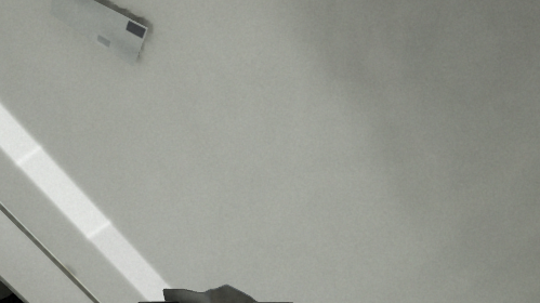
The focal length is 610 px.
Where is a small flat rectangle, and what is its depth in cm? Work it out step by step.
Pixel: (92, 25)
Edge pixels: (51, 2), (140, 47)
Size in pixels = sqrt((140 - 51)^2 + (47 - 2)^2) = 100 px
Actual size: about 2.4 cm
Depth = focal length * actual size / size in pixels = 610 * 2.4 / 100 = 14.6 cm
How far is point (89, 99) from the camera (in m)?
0.16
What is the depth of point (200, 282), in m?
0.19
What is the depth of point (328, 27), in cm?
15.6
